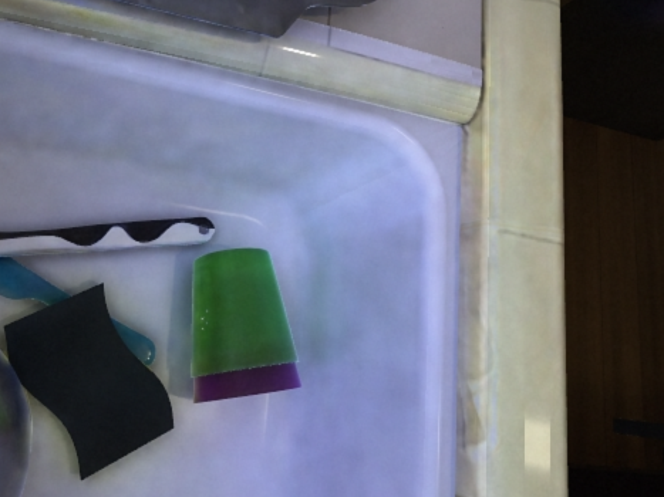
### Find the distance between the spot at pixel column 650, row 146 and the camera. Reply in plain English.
From the lens, the spot at pixel column 650, row 146 is about 72.3 inches away.

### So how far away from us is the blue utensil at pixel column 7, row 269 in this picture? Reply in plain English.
In camera coordinates, the blue utensil at pixel column 7, row 269 has a depth of 17.1 inches.

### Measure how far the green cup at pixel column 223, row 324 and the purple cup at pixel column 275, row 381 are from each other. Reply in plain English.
The 3D distance between the green cup at pixel column 223, row 324 and the purple cup at pixel column 275, row 381 comes to 2.0 inches.

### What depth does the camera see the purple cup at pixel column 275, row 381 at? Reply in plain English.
The purple cup at pixel column 275, row 381 is at a depth of 17.0 inches.

